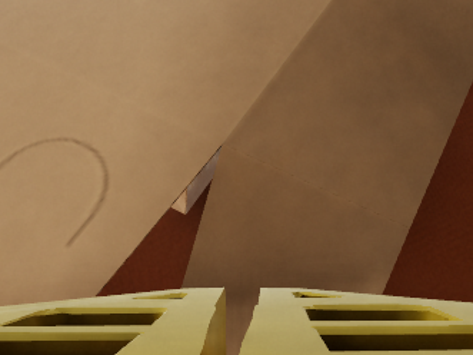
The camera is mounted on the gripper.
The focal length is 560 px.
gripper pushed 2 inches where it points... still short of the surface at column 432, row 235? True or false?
True.
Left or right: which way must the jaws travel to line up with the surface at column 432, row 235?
Right.
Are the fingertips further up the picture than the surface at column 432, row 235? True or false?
False.
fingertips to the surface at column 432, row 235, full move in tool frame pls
1.8 inches to the right, 0.6 inches down, 2.7 inches forward.
